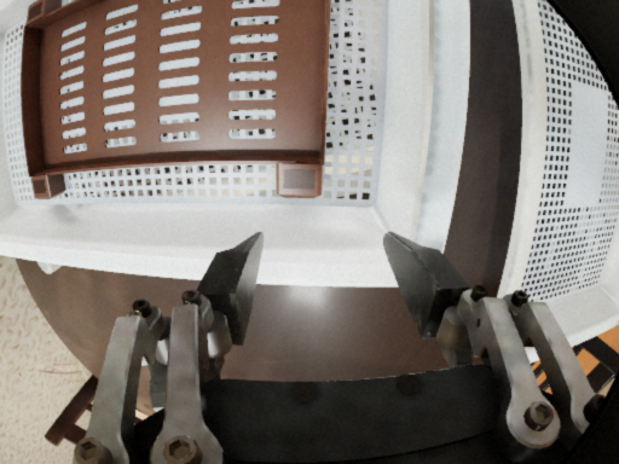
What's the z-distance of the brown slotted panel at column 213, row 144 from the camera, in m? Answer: 0.217 m
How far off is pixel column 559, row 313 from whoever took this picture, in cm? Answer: 28.7 cm
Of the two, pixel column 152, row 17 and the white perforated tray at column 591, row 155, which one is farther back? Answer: the white perforated tray at column 591, row 155
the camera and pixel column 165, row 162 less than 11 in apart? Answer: yes
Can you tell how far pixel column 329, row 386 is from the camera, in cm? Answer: 4.6 cm
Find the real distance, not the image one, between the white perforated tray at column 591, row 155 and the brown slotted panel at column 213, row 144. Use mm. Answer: 424 mm
